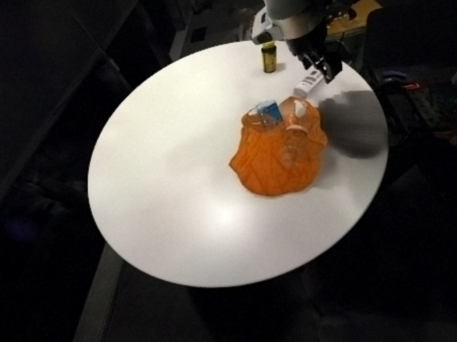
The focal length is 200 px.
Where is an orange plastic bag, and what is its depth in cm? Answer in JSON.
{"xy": [279, 152], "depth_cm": 40.2}
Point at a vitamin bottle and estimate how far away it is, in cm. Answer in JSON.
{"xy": [265, 55], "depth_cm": 64.0}
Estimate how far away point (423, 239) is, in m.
1.13
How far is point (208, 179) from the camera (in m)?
0.50
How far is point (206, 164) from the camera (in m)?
0.53
